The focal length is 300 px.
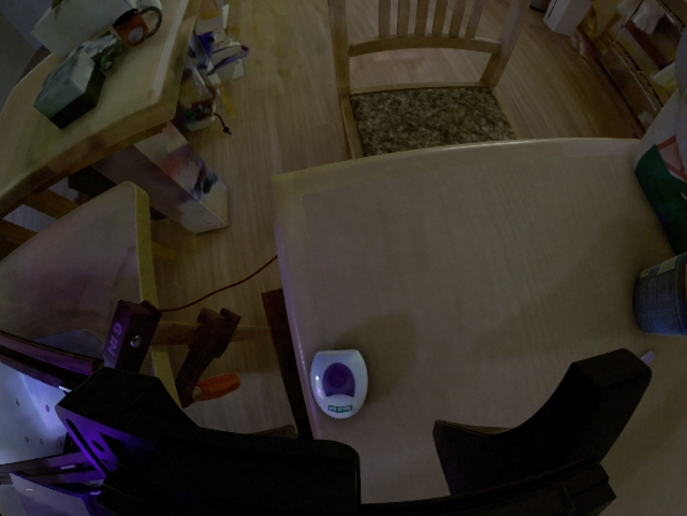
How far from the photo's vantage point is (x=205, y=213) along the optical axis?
90.4 cm

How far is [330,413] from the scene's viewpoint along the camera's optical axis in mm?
189

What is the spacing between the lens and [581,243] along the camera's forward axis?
0.735 feet

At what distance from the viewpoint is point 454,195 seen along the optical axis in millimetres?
237

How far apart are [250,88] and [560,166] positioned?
1.360 m

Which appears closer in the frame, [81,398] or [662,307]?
[81,398]

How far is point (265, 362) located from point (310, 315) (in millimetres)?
824

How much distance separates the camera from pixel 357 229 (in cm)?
23.4

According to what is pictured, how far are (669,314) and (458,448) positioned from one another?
0.262 m

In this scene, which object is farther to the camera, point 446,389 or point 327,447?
point 446,389

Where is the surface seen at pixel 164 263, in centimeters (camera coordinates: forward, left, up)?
(103.3, 70.6, -2.3)

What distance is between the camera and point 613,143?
0.815ft

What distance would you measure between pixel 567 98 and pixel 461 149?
1.657m

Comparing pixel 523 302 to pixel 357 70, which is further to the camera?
pixel 357 70

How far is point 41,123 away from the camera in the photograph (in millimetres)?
344

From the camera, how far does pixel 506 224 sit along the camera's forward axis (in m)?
0.230

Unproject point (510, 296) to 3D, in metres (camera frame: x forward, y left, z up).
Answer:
(0.217, -0.137, -0.031)
